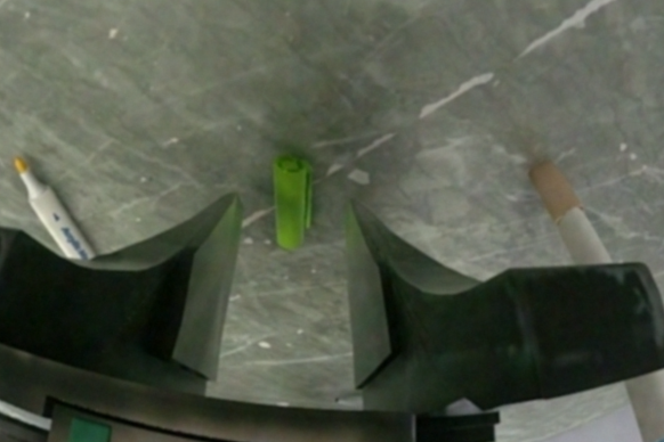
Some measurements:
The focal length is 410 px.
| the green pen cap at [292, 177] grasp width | 15 millimetres. |
